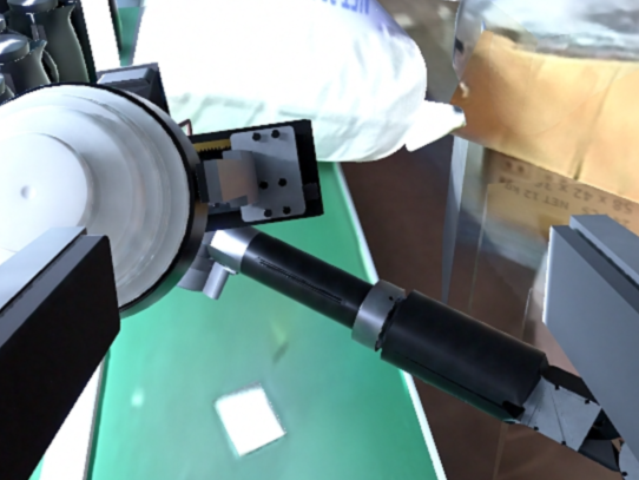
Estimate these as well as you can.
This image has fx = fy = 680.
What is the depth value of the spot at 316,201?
30.1 centimeters
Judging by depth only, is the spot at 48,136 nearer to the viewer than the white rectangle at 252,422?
Yes
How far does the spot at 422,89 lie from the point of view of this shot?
101.0 centimeters
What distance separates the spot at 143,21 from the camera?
114.5 centimeters
